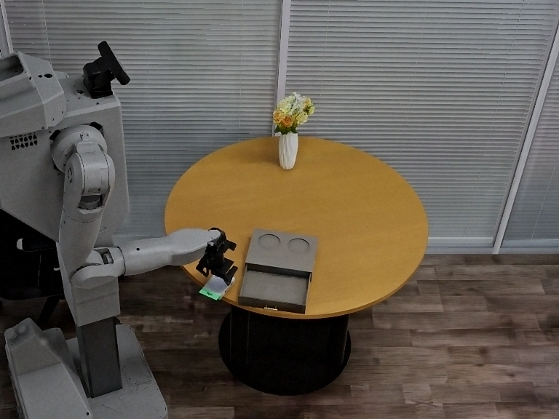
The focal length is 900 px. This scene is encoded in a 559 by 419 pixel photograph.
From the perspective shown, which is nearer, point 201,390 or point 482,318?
point 201,390

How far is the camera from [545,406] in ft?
12.374

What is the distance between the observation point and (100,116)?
8.408 ft

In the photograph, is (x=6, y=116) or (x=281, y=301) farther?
(x=281, y=301)

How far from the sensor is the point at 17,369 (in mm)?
3146

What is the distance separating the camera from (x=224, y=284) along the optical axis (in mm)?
3159

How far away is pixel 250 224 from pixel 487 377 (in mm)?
1280

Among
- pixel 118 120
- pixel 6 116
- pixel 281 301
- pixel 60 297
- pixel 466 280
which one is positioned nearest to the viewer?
pixel 6 116

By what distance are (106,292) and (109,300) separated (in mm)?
55

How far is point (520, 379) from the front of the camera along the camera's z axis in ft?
12.698

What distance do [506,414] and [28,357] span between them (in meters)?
1.929

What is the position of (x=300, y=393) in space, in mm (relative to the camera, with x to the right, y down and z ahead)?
(89, 764, 3749)

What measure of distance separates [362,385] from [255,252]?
925mm

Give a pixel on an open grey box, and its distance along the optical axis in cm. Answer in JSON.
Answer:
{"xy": [274, 252], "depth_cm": 324.4}

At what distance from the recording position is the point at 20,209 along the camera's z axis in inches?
104.28

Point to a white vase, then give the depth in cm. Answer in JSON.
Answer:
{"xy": [285, 156], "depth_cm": 362.1}

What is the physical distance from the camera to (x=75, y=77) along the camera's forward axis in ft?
8.675

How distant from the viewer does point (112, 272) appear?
2.805 metres

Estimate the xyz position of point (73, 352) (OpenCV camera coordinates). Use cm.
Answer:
(-80.7, 56.1, 355.1)
